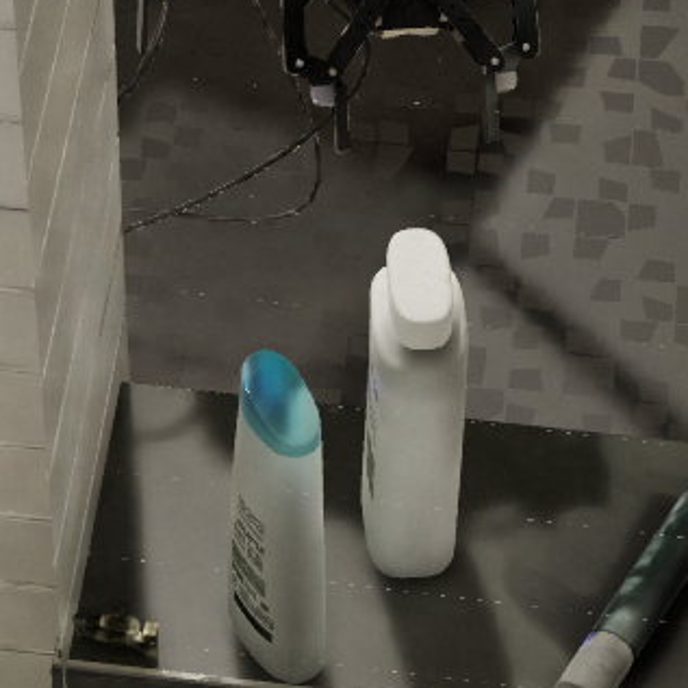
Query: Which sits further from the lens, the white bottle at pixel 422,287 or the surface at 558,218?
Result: The surface at 558,218.
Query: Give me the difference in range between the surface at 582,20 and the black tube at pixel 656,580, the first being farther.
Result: Approximately 1.64 m.
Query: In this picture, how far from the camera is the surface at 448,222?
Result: Approximately 3.46 m.
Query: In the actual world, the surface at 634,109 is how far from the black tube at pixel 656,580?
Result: Approximately 1.61 m.
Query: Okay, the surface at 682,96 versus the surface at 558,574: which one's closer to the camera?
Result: The surface at 558,574.
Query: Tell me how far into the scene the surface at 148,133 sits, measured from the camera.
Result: Approximately 3.53 m.
